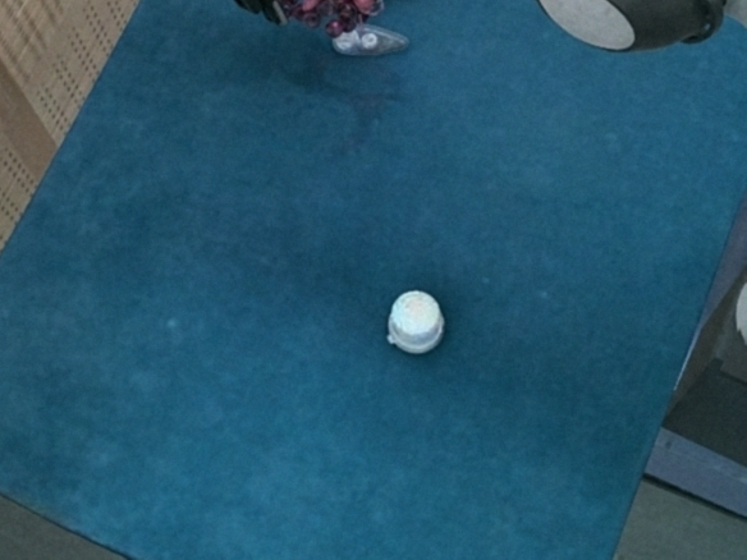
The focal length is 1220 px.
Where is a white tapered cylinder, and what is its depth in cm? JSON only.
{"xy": [412, 316], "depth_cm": 121.2}
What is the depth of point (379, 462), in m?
1.207
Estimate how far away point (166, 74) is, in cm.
140.7
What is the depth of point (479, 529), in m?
1.170
